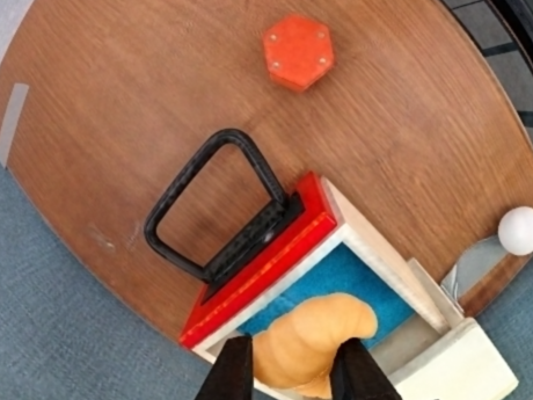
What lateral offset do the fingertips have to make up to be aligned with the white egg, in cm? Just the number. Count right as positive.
+20.4
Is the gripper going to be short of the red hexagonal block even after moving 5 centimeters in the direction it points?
Yep.
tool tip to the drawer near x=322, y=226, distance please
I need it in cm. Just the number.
5.6
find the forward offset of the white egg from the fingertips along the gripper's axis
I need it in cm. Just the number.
7.4
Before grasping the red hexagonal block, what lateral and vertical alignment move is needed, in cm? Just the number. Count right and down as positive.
(+0.2, -14.1)
